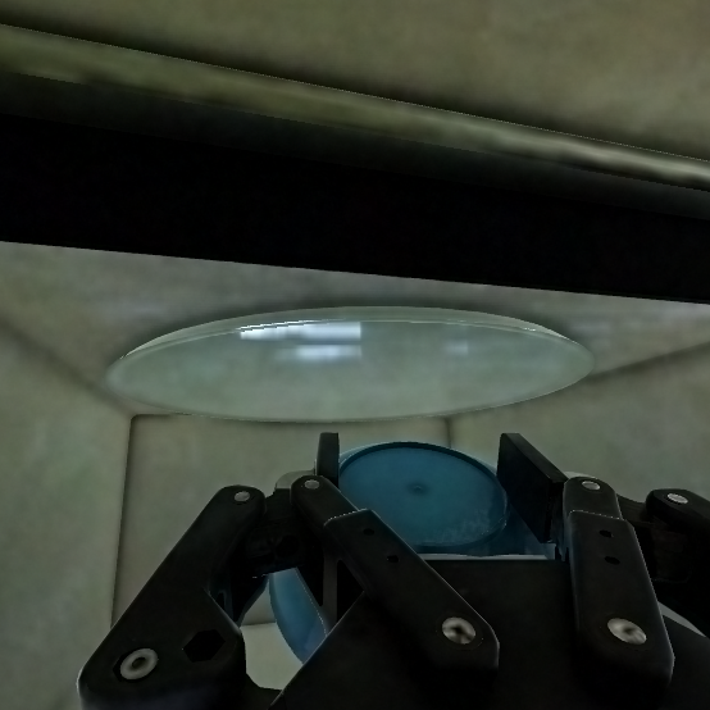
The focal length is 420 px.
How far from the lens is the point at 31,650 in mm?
209

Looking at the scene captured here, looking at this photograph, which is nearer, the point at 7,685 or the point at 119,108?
the point at 119,108

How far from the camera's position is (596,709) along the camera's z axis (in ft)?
0.198

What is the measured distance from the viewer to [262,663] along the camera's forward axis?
31.7 centimetres

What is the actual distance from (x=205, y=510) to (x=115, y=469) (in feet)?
1.083

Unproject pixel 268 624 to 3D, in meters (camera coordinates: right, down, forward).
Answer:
(-0.087, 0.268, 0.401)

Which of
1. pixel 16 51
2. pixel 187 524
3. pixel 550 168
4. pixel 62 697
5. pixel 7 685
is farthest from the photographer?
pixel 187 524

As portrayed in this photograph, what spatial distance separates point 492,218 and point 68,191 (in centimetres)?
14.2

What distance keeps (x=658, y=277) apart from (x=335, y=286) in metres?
0.133

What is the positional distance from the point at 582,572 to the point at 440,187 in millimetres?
131

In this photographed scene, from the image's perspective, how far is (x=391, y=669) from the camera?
2.52 inches

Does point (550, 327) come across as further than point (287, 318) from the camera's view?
Yes

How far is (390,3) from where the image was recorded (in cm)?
12.1

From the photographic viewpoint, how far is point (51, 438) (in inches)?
9.00

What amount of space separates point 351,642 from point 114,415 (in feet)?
1.180

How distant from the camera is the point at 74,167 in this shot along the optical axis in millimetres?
121

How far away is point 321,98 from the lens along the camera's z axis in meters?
0.136

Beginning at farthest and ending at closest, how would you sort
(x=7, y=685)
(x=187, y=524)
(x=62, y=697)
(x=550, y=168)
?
(x=187, y=524)
(x=62, y=697)
(x=7, y=685)
(x=550, y=168)

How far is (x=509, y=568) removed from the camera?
0.289 feet

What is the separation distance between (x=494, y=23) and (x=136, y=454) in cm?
43.4

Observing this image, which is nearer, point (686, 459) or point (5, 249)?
point (5, 249)

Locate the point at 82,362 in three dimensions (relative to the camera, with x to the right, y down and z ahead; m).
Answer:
(-0.157, 0.005, 0.231)

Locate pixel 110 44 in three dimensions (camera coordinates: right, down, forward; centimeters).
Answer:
(-7.4, -9.3, 12.5)
